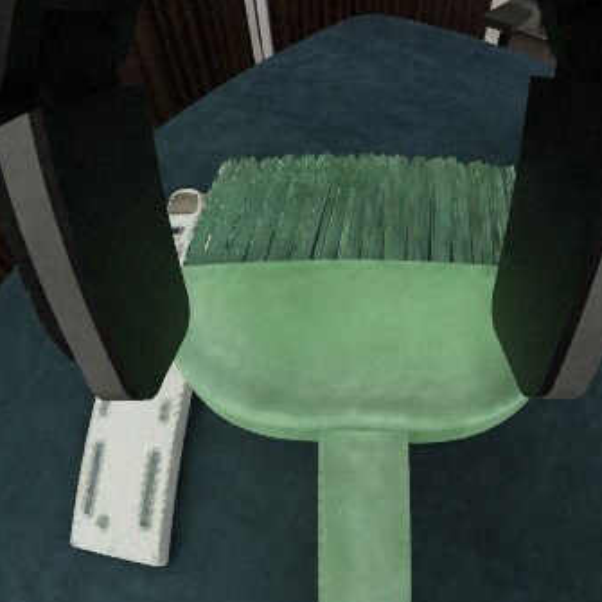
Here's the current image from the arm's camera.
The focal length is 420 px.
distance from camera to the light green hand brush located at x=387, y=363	10 centimetres
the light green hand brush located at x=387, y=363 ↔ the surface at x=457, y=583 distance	16 centimetres
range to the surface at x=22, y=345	29 centimetres
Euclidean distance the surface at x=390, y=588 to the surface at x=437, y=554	14 centimetres
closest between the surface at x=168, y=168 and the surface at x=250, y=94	the surface at x=168, y=168
